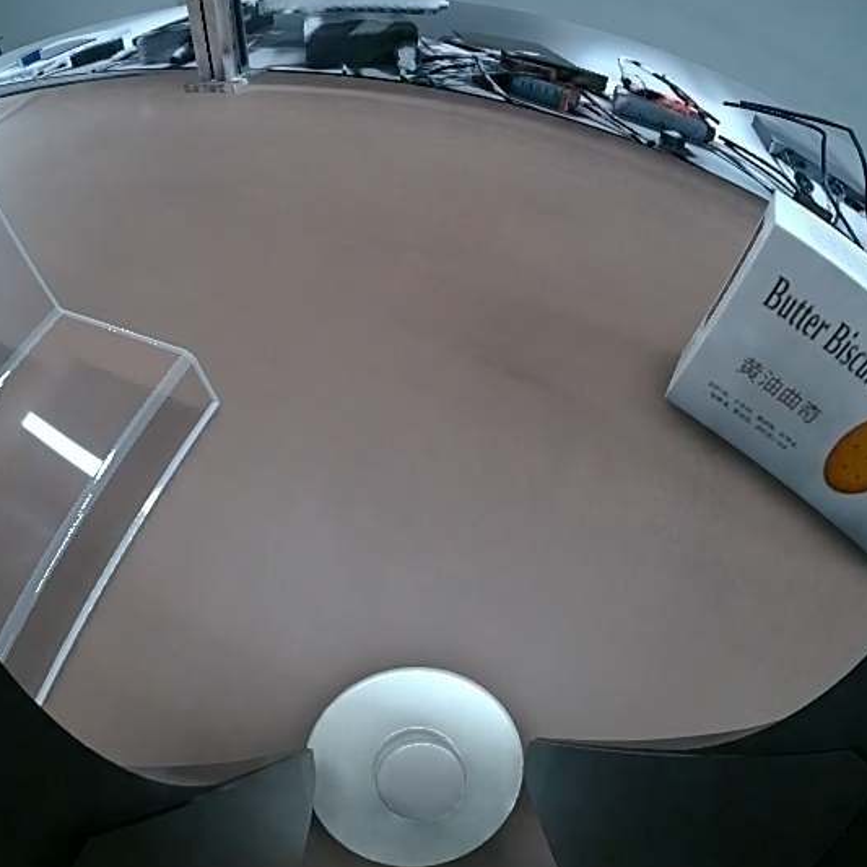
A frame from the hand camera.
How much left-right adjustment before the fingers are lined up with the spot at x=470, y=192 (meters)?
0.05 to the right
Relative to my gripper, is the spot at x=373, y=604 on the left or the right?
left
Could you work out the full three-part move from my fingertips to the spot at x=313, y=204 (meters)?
0.05 to the left / 0.18 up / 0.20 forward
